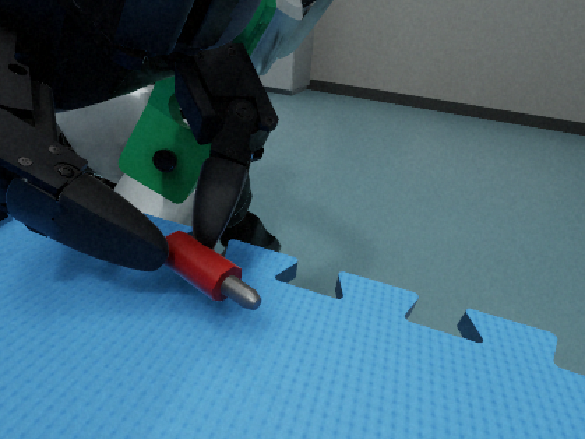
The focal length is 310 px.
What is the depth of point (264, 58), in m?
0.176
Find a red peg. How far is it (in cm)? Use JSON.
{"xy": [198, 257], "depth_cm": 10.1}
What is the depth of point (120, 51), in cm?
6.9
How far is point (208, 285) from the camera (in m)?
0.098
